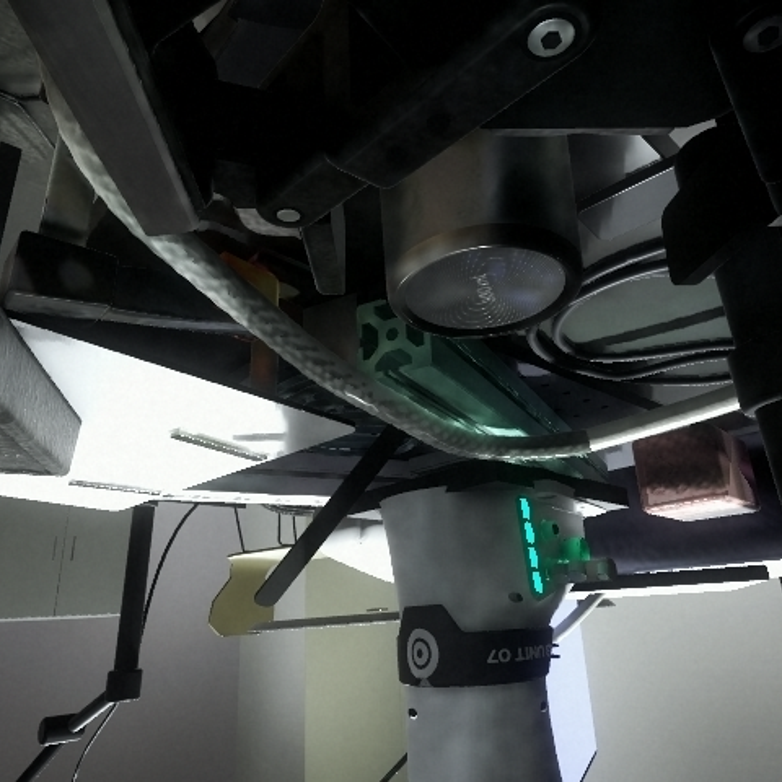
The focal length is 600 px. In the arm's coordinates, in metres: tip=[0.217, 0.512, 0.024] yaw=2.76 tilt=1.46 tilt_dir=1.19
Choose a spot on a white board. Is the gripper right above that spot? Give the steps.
White board: at (119, 391)
Where the gripper would land: (480, 99)
Error right in the picture: about -0.150 m
Error up in the picture: about -0.105 m
Picture right, in the arm's axes = (cos(yaw), sin(yaw)) = (cos(2.76), sin(2.76)) = (-0.928, 0.372)
Picture up, in the arm's axes = (-sin(yaw), cos(yaw)) = (-0.372, -0.928)
Move = error right * picture right + error up * picture up = -0.150 * (-0.928, 0.372) + (-0.105) * (-0.372, -0.928) = (0.178, 0.042) m
Goal = tip + move = (0.217, 0.512) + (0.178, 0.042) = (0.395, 0.554) m
Distance to move = sqrt(0.178^2 + 0.042^2) = 0.183 m
Lined up (within 0.02 m)? 0.183 >= 0.02, so no
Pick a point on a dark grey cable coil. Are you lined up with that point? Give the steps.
Dark grey cable coil: at (626, 259)
Where the gripper would land: (480, 99)
Error right in the picture: about 0.079 m
Error up in the picture: about -0.087 m
Picture right, in the arm's axes = (cos(yaw), sin(yaw)) = (cos(2.76), sin(2.76)) = (-0.928, 0.372)
Picture up, in the arm's axes = (-sin(yaw), cos(yaw)) = (-0.372, -0.928)
Move = error right * picture right + error up * picture up = 0.079 * (-0.928, 0.372) + (-0.087) * (-0.372, -0.928) = (-0.041, 0.110) m
Goal = tip + move = (0.217, 0.512) + (-0.041, 0.110) = (0.176, 0.622) m
Distance to move = sqrt((-0.041)^2 + 0.110^2) = 0.117 m
Lined up (within 0.02 m)? 0.117 >= 0.02, so no
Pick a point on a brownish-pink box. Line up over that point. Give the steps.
Brownish-pink box: at (694, 471)
Where the gripper would land: (480, 99)
Error right in the picture: about 0.221 m
Error up in the picture: about -0.339 m
Picture right, in the arm's axes = (cos(yaw), sin(yaw)) = (cos(2.76), sin(2.76)) = (-0.928, 0.372)
Picture up, in the arm's axes = (-sin(yaw), cos(yaw)) = (-0.372, -0.928)
Move = error right * picture right + error up * picture up = 0.221 * (-0.928, 0.372) + (-0.339) * (-0.372, -0.928) = (-0.079, 0.397) m
Goal = tip + move = (0.217, 0.512) + (-0.079, 0.397) = (0.138, 0.909) m
Distance to move = sqrt((-0.079)^2 + 0.397^2) = 0.405 m
Lined up already (within 0.02 m)? 0.405 >= 0.02, so no
